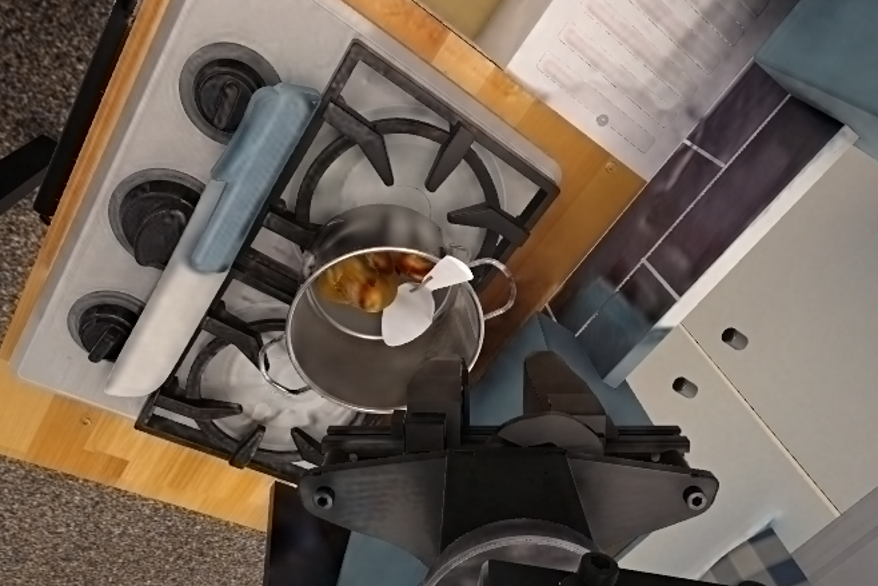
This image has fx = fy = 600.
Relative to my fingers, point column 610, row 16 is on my right.
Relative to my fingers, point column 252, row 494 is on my left.
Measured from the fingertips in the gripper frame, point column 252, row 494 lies 0.173m to the left, 0.171m down and 0.208m forward.
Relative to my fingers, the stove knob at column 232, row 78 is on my left.
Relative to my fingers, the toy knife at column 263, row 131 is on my left.
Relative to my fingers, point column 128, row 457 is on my left.
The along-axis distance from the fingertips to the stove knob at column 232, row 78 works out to 0.102m.
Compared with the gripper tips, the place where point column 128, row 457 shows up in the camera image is lower.
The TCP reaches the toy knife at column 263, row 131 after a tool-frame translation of 0.106m to the left, 0.089m up and 0.101m forward.
